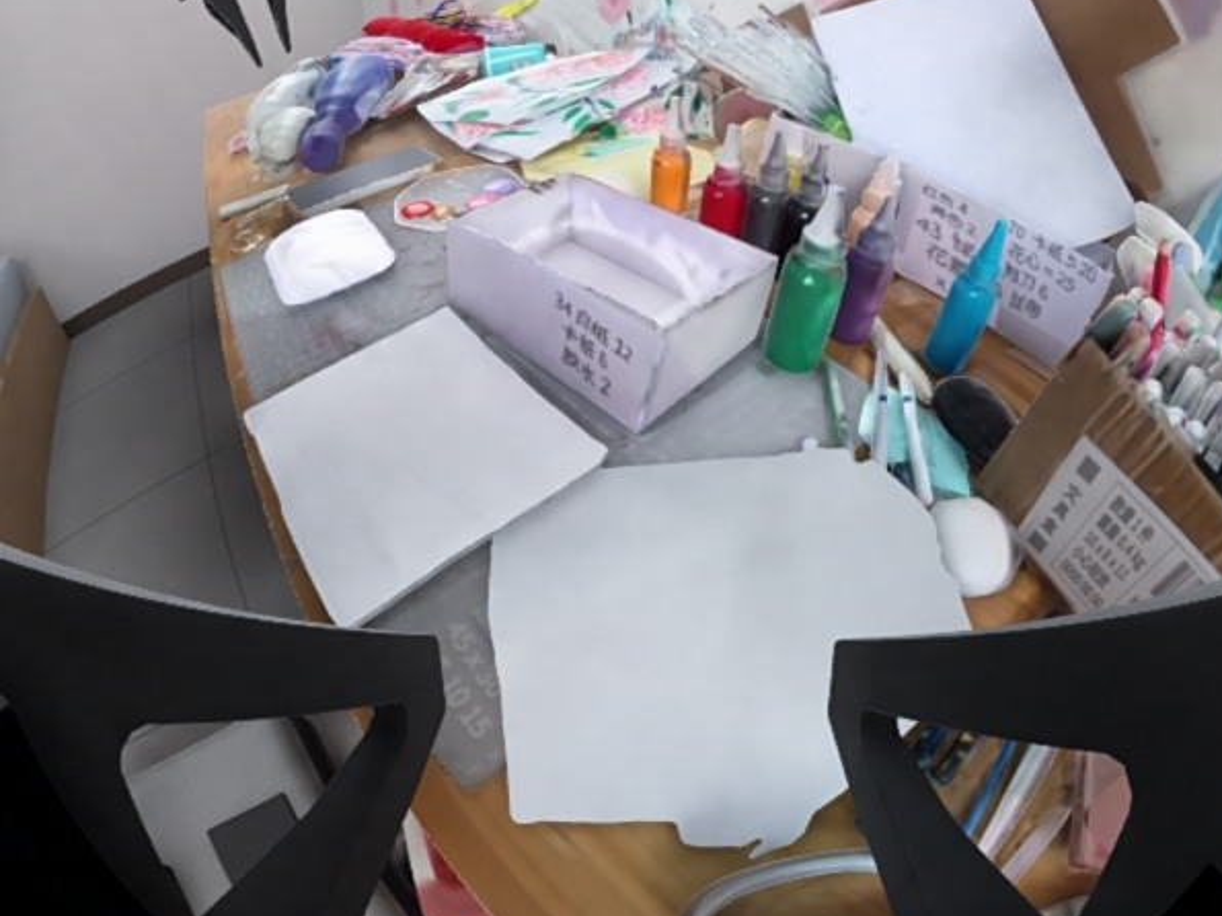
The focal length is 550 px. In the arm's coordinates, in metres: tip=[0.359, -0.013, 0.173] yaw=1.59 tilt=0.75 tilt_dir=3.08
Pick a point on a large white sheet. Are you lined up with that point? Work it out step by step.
Large white sheet: at (680, 604)
Going straight down, the gripper lands at: (619, 770)
Offset right in the picture: about 0.022 m
Offset up in the picture: about 0.067 m
Picture right, in the arm's axes = (cos(yaw), sin(yaw)) = (cos(1.59), sin(1.59)) = (-0.019, 1.000)
Picture up, in the arm's axes = (-sin(yaw), cos(yaw)) = (-1.000, -0.019)
Move = offset right * picture right + offset up * picture up = 0.022 * (-0.019, 1.000) + 0.067 * (-1.000, -0.019) = (-0.067, 0.021) m
New position = tip + move = (0.359, -0.013) + (-0.067, 0.021) = (0.292, 0.008) m
Length of the move = sqrt((-0.067)^2 + 0.021^2) = 0.070 m
Lined up (within 0.02 m)? 0.070 >= 0.02, so no
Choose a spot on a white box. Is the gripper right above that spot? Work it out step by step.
White box: at (555, 265)
Going straight down, the gripper lands at: (619, 770)
Offset right in the picture: about -0.059 m
Offset up in the picture: about 0.305 m
Picture right, in the arm's axes = (cos(yaw), sin(yaw)) = (cos(1.59), sin(1.59)) = (-0.019, 1.000)
Picture up, in the arm's axes = (-sin(yaw), cos(yaw)) = (-1.000, -0.019)
Move = offset right * picture right + offset up * picture up = -0.059 * (-0.019, 1.000) + 0.305 * (-1.000, -0.019) = (-0.304, -0.065) m
New position = tip + move = (0.359, -0.013) + (-0.304, -0.065) = (0.055, -0.078) m
Length of the move = sqrt((-0.304)^2 + (-0.065)^2) = 0.311 m
Lined up (within 0.02 m)? 0.311 >= 0.02, so no
